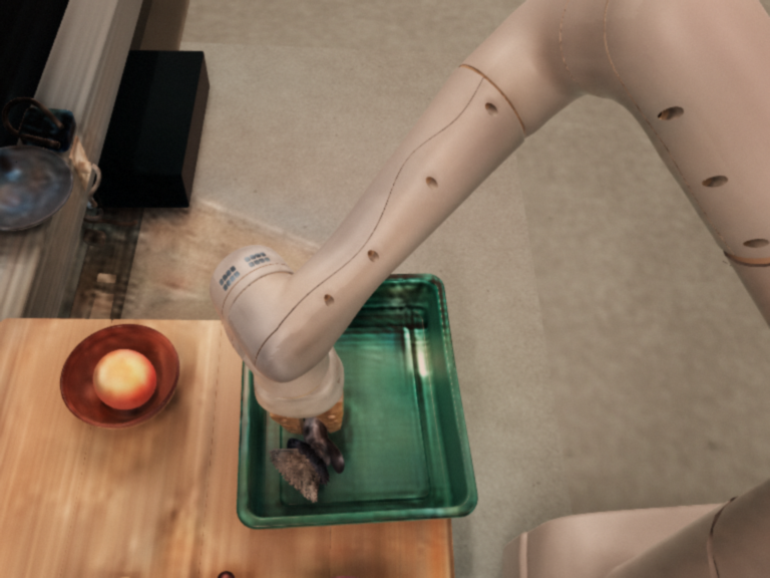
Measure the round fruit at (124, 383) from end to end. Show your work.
Real span ≈ 7.4 cm
Edges: (124, 349), (124, 409)
Span in pixels = 409 − 349 = 60 px
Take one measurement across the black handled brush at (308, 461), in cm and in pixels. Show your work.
Real span ≈ 6.9 cm
Edges: (287, 480), (331, 441)
Span in pixels = √((331 − 287)² + (480 − 441)²) = 59 px
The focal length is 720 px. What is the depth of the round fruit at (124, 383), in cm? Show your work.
Distance = focal length × real span ÷ span in pixels = 720 × 7.4 ÷ 60 = 88.8 cm
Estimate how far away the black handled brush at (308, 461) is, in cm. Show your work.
Distance = focal length × real span ÷ span in pixels = 720 × 6.9 ÷ 59 = 84.2 cm
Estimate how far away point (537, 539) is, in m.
1.125
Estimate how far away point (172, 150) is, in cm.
163.3
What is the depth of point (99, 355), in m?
0.938
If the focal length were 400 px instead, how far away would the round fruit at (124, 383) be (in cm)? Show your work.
Distance = focal length × real span ÷ span in pixels = 400 × 7.4 ÷ 60 = 49.3 cm
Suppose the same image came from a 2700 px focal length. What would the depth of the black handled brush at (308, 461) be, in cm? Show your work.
Distance = focal length × real span ÷ span in pixels = 2700 × 6.9 ÷ 59 = 315.8 cm
